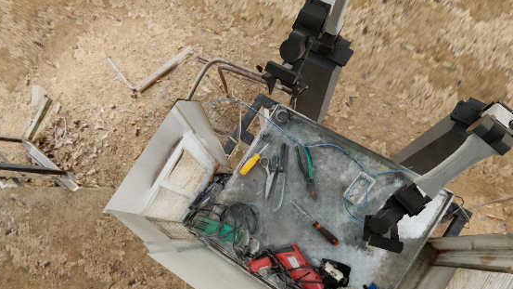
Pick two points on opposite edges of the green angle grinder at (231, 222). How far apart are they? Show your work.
Physical size: about 17.2 cm
Edge pixels: (220, 240), (244, 203)
Size in the image = sqrt((244 - 220)^2 + (240 - 203)^2) = 44 px
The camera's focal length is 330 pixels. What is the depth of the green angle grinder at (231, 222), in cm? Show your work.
Distance = focal length * physical size / size in the image = 330 * 17.2 / 44 = 129.0 cm
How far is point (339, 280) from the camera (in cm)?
117.8
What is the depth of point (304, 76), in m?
1.467
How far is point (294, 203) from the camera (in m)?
1.239
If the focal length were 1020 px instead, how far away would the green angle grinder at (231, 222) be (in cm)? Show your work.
Distance = focal length * physical size / size in the image = 1020 * 17.2 / 44 = 398.7 cm
